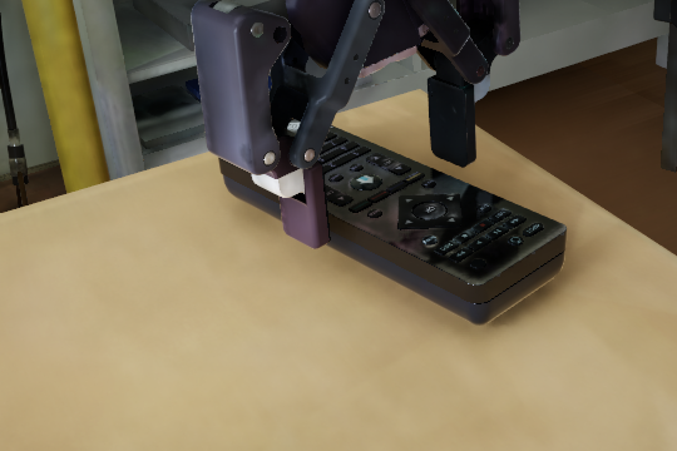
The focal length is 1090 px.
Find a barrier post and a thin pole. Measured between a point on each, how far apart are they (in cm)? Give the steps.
Barrier post: pixel (74, 123), depth ≈ 147.5 cm
Thin pole: pixel (21, 165), depth ≈ 193.5 cm
Offset across the image ≈ 23.4 cm
Depth offset = 193.5 − 147.5 = 46.0 cm
Total distance = √(offset across the image² + depth offset²) = √(23.4² + 46.0²) = 51.6 cm
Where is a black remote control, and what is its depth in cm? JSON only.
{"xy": [493, 257], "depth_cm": 40.4}
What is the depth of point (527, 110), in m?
2.251
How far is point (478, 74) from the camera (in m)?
0.449
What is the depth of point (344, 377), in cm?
39.1
